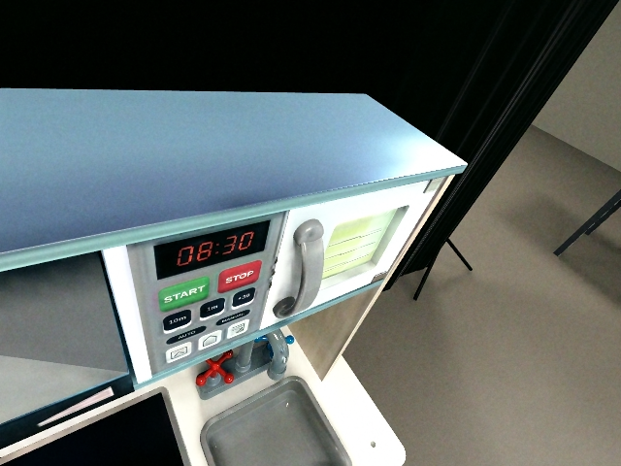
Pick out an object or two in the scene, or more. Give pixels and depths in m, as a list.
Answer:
- faucet [277,363]: 0.368 m
- red tap handle [230,378]: 0.413 m

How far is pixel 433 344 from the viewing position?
62.74 inches

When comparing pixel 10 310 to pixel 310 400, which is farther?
pixel 310 400

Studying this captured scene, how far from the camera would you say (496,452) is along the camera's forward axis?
1284 mm

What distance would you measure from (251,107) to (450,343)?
1703 mm

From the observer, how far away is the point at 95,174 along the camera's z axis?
0.467 feet

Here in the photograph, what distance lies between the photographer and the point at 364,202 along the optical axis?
214 millimetres

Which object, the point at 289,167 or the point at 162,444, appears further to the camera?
the point at 162,444

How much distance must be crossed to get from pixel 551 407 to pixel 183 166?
6.441 ft

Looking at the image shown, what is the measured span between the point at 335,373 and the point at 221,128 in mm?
439

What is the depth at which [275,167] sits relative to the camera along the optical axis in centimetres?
18.1

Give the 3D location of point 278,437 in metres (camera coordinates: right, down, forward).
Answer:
(-0.047, 0.303, 0.481)

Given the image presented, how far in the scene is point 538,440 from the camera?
136.3cm

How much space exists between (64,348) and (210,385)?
0.294 meters

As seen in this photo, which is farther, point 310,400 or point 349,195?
point 310,400

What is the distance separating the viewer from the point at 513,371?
62.63 inches

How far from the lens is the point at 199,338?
0.710 ft

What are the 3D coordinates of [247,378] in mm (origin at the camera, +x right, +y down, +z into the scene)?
(-92, 212, 474)
